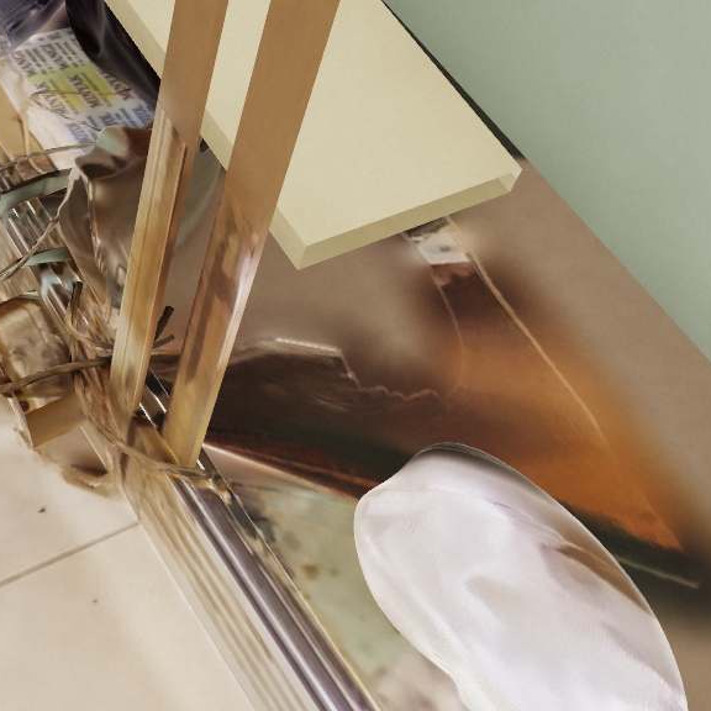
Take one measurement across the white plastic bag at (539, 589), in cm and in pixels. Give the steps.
Physical size ≈ 13.4 cm
Opposite edges: (447, 673), (596, 539)
Size in pixels = √((596 - 447)² + (673 - 539)²) = 200 px
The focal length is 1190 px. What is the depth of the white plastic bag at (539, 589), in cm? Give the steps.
Distance from the camera = focal length · physical size / size in pixels = 1190 · 13.4 / 200 = 79.7 cm
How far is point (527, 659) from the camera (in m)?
0.754
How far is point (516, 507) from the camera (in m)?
0.787
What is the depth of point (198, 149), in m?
0.868
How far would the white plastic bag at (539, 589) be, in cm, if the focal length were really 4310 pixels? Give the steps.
Distance from the camera = focal length · physical size / size in pixels = 4310 · 13.4 / 200 = 288.8 cm
